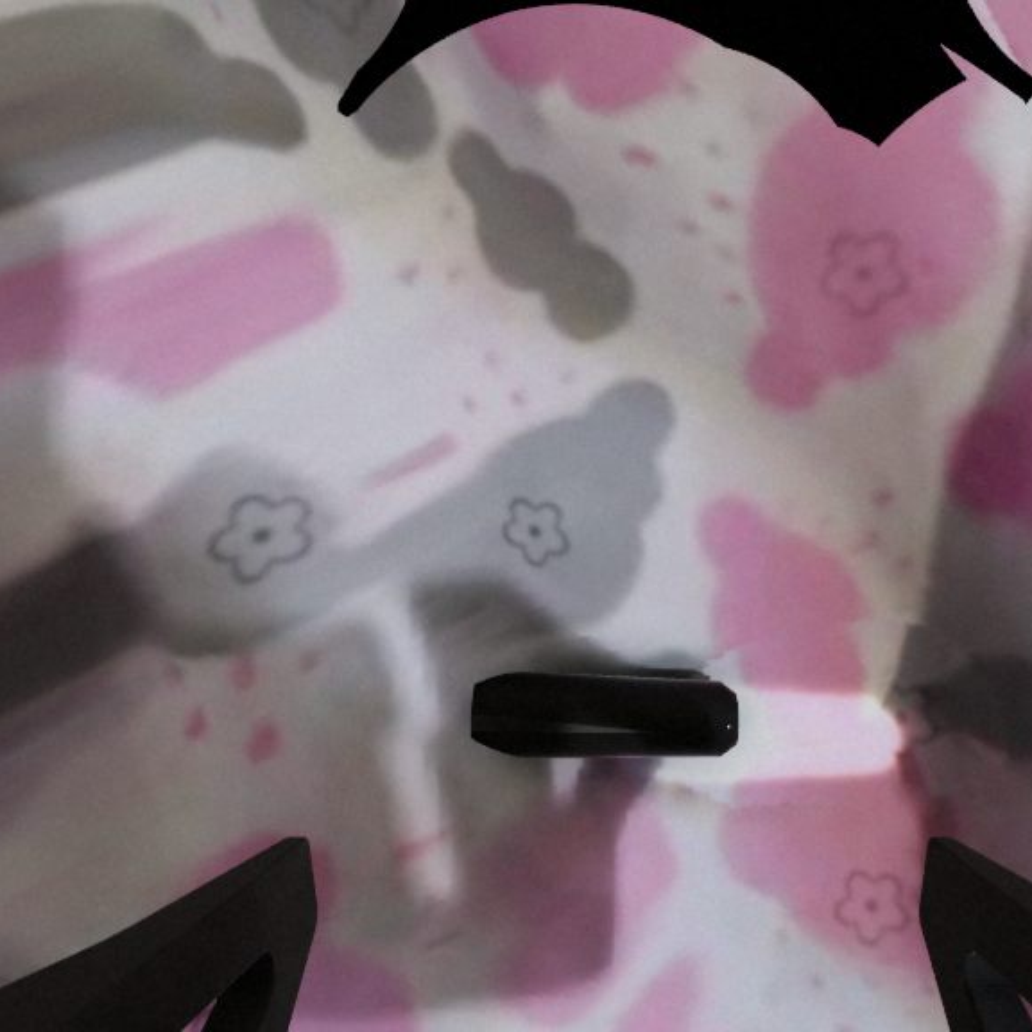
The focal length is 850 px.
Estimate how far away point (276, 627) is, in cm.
15.0
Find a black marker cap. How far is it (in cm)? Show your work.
Pixel: (547, 715)
Opposite edges: (471, 714), (738, 714)
Apparent size = 738 - 471 = 267 px
Actual size: about 5.0 cm
Distance = focal length * actual size / apparent size = 850 * 5.0 / 267 = 15.9 cm
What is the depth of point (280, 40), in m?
0.17
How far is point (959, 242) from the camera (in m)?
0.14
